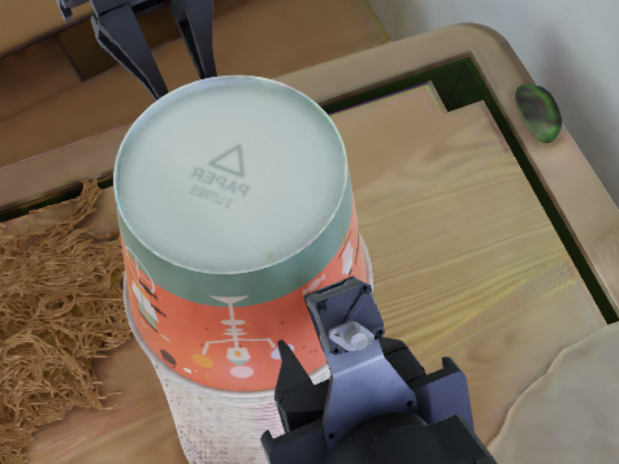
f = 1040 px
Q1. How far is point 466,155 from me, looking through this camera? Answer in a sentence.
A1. It's 110.0 centimetres away.

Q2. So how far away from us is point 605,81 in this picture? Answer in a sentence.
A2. I'd estimate 112.1 centimetres.

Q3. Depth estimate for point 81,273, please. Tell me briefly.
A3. 100.4 centimetres.

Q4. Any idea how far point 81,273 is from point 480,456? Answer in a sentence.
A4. They're about 62.9 centimetres apart.

